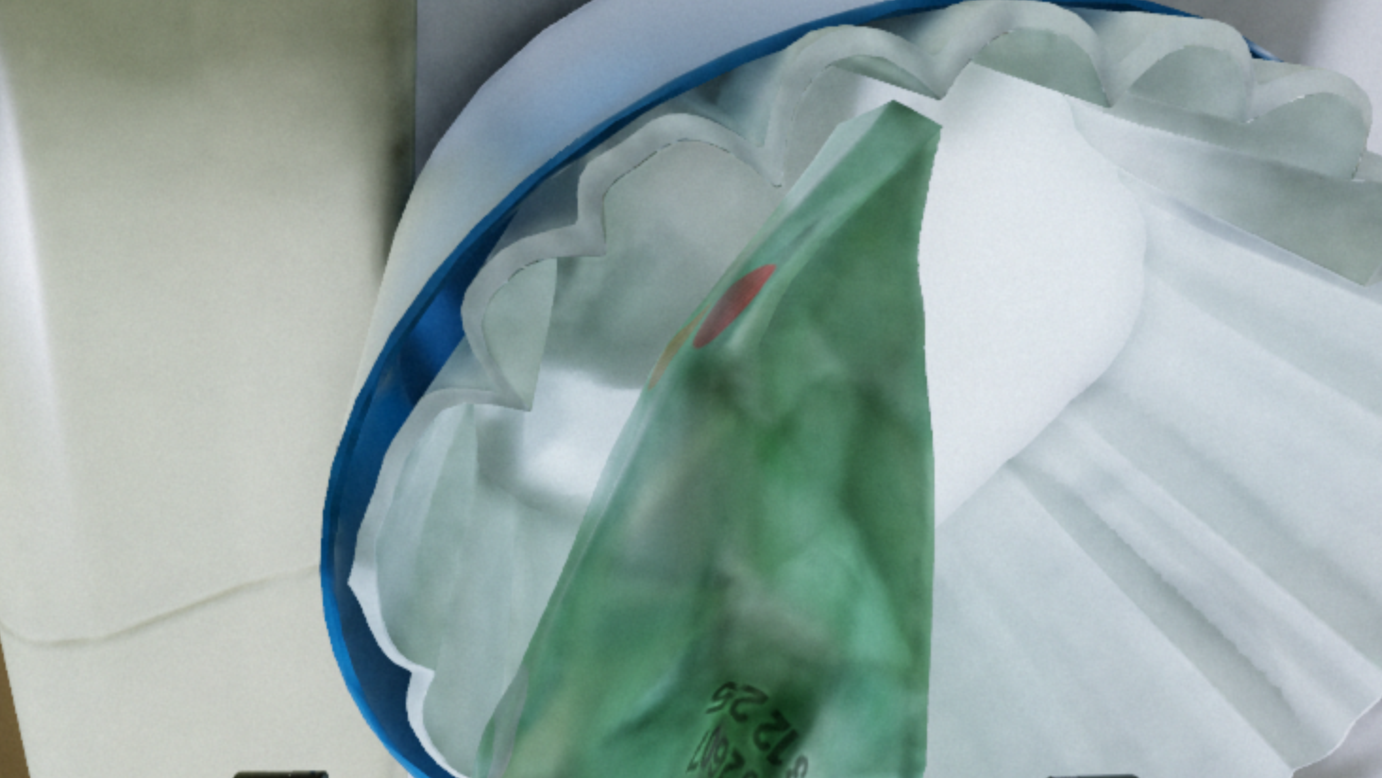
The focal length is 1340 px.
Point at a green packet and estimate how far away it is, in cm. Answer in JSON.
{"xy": [792, 648], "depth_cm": 10.0}
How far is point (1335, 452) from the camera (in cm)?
15.5
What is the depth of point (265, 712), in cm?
20.1
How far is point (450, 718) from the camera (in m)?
0.152
